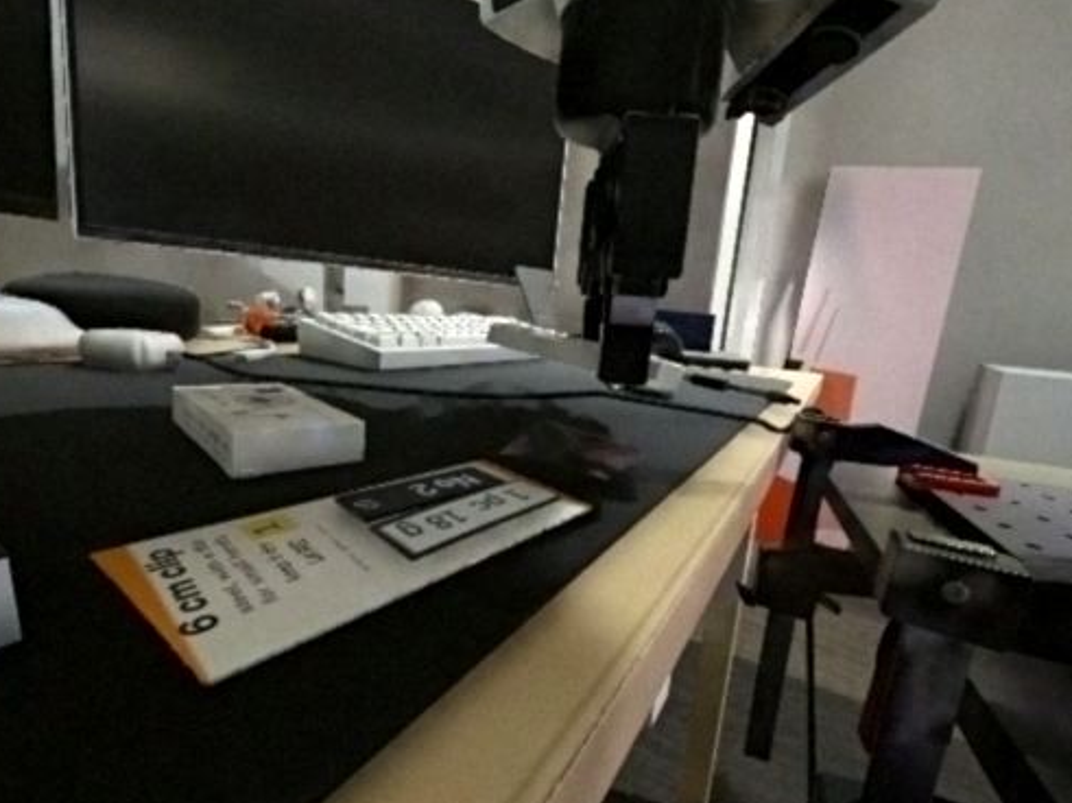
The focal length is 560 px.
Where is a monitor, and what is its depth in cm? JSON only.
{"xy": [317, 73], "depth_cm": 70.4}
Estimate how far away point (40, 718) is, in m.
0.084
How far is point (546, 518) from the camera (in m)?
0.160
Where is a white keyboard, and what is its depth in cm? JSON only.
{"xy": [466, 339], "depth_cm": 54.0}
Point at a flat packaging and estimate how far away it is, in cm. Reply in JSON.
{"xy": [249, 588], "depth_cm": 11.9}
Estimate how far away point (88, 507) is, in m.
0.159
